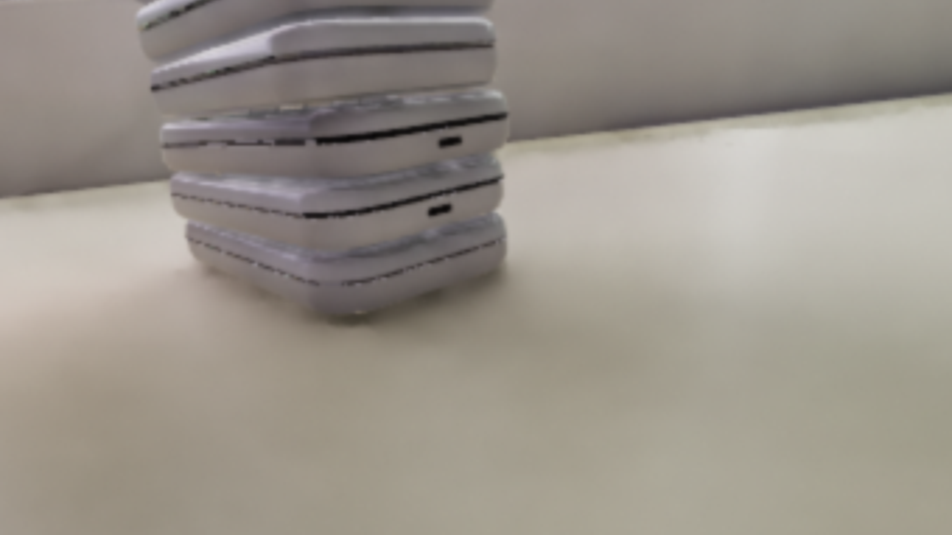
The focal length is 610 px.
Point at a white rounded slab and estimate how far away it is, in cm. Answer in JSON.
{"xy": [289, 43], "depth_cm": 11.6}
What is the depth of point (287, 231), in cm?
13.7
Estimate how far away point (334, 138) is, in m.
0.125
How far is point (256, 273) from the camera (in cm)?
15.9
